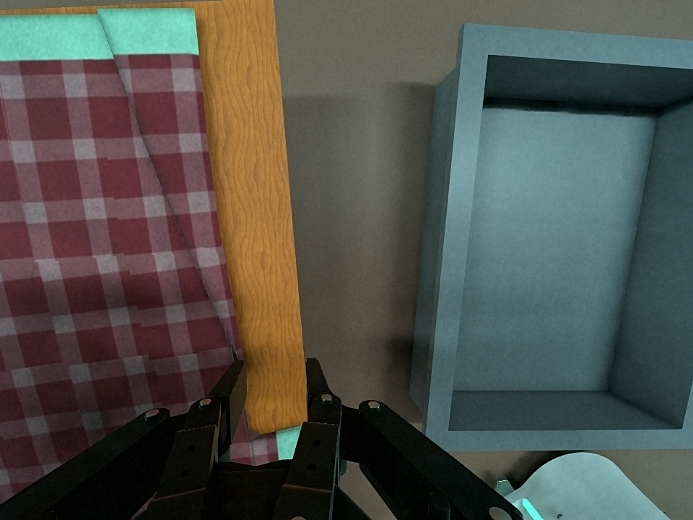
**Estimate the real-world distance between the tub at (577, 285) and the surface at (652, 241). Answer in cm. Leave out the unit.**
8.4

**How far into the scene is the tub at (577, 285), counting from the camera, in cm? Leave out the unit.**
36.3

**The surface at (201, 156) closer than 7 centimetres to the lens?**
No.

